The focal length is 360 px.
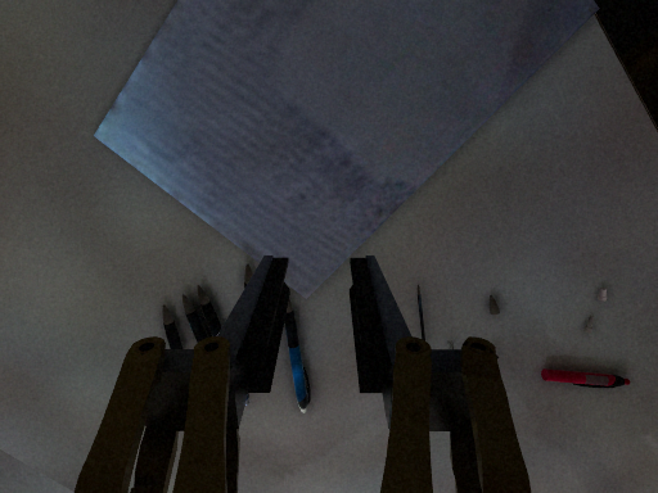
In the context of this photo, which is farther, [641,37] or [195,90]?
[641,37]

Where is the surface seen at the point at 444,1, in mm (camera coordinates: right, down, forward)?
(75, -161, 239)

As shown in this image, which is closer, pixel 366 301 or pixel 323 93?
pixel 366 301

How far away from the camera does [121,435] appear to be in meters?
0.08

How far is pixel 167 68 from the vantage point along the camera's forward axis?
255 millimetres

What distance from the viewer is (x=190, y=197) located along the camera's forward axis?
0.29 meters

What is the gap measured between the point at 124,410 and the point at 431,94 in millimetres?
259

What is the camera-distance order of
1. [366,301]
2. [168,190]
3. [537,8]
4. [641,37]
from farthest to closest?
1. [641,37]
2. [168,190]
3. [537,8]
4. [366,301]

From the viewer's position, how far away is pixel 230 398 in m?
0.10

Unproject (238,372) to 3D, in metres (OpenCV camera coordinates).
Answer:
(-0.027, 0.038, 0.109)

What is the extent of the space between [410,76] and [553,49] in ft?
0.32

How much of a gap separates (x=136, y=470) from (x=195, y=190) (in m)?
0.22

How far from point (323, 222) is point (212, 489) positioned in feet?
0.79

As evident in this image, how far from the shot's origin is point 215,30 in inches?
9.68

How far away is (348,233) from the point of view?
0.988ft

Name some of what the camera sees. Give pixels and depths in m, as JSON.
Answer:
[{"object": "blue pen", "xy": [292, 331], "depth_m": 0.329}]

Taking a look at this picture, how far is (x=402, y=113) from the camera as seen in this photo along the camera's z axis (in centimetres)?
26.5

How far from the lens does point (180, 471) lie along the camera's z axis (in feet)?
0.22
